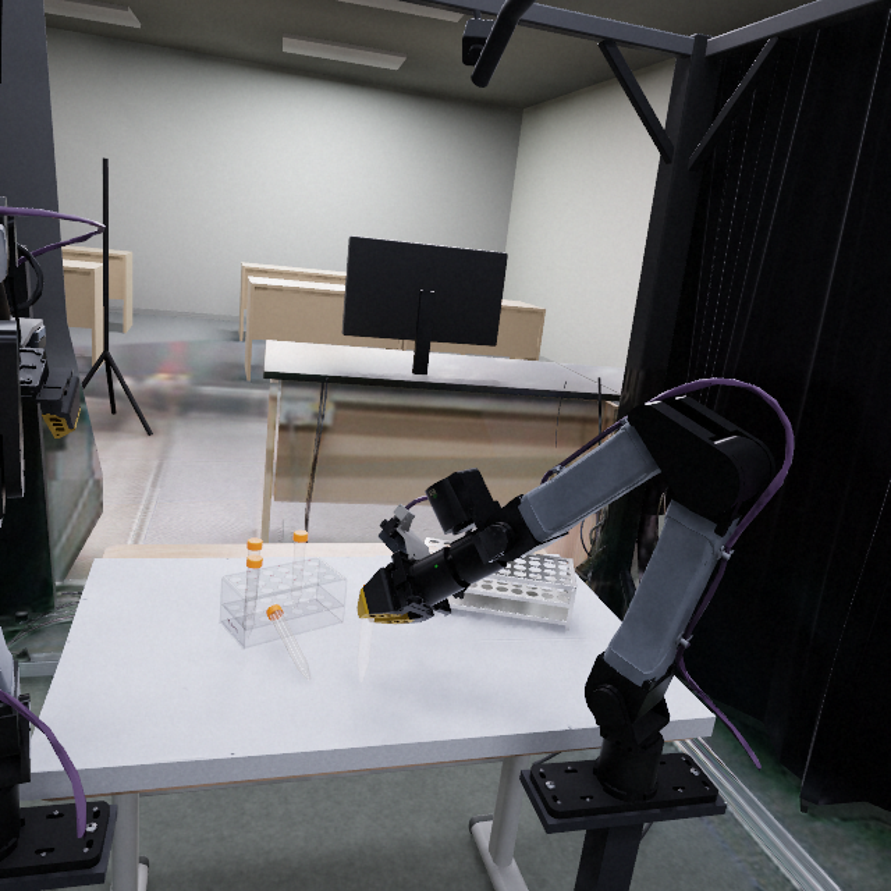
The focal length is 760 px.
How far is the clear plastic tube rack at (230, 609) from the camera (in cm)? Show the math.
Real span ≈ 17.5 cm
Edges: (220, 615), (346, 590)
Apparent span = sqrt((346 - 220)^2 + (615 - 590)^2) = 128 px
Depth = focal length * real span / apparent span = 760 * 17.5 / 128 = 103.9 cm
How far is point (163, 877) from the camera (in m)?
1.440
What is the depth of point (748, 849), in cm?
167.6
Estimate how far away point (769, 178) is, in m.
1.845
